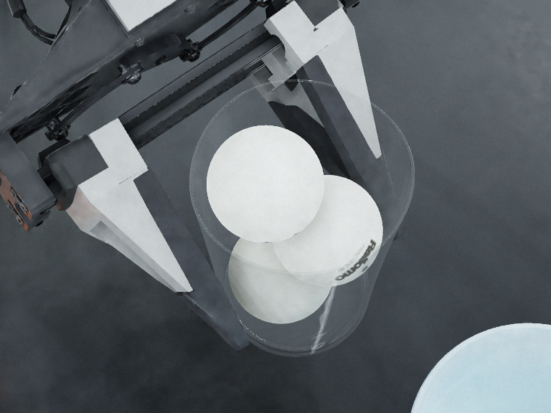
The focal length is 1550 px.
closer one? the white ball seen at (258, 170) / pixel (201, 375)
white ball seen at (258, 170)
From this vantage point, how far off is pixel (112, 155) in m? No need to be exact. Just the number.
0.54
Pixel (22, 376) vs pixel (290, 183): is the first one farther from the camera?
yep
